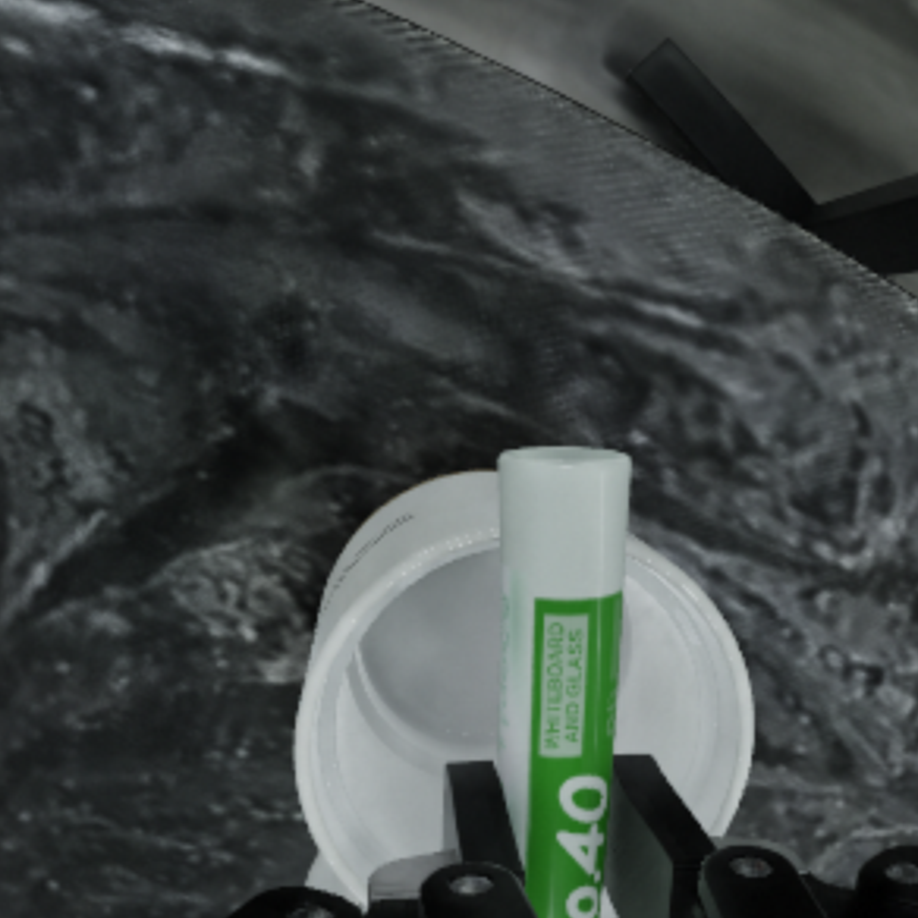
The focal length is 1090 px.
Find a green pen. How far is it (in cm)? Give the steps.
Position in the image: (551, 825)
Opposite edges: (500, 716), (615, 716)
Size in pixels = 615 - 500 = 115 px
Physical size ~ 1.6 cm
Depth = focal length * physical size / size in pixels = 1090 * 1.6 / 115 = 15.2 cm
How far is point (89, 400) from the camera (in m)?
0.303
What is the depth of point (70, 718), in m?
0.317
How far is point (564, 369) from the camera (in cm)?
29.7
